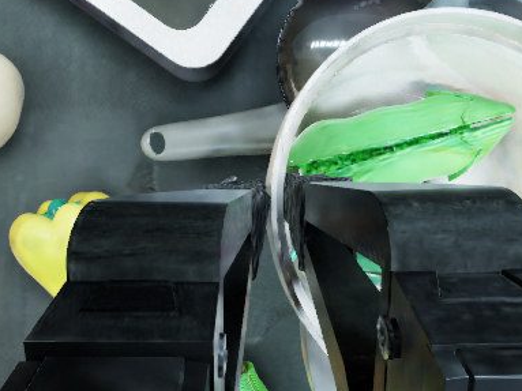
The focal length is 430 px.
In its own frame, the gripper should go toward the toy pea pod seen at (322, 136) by 1.8 cm to the right and 1.1 cm up.
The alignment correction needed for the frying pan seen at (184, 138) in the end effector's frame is 4.2 cm to the left and 1.3 cm down.
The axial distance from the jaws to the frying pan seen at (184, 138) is 9.2 cm.
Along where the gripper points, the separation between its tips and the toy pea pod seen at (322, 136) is 2.2 cm.
